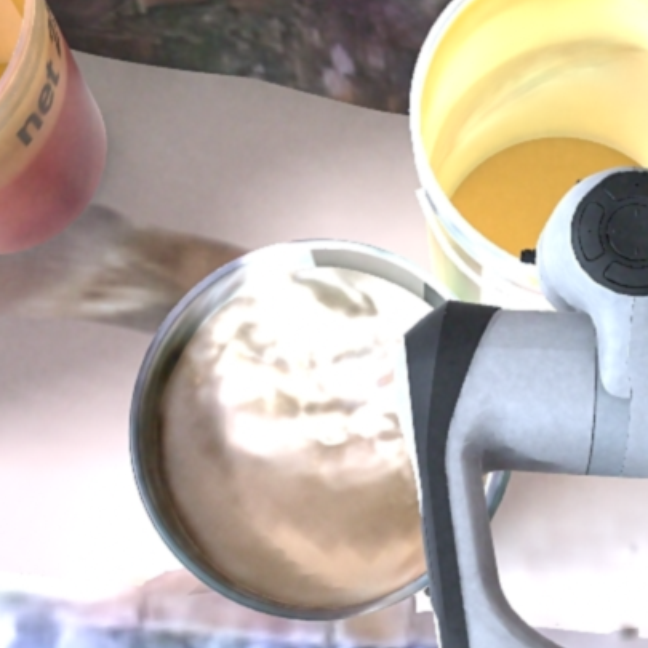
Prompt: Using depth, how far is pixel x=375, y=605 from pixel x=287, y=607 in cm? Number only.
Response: 7.1

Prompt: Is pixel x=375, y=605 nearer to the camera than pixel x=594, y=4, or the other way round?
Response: pixel x=375, y=605

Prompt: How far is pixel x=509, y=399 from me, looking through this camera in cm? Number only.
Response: 70.2

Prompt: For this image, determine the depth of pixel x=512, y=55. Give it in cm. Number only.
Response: 124.3

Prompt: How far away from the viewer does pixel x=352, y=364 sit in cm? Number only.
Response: 106.7

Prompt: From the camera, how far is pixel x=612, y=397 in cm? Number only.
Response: 69.7

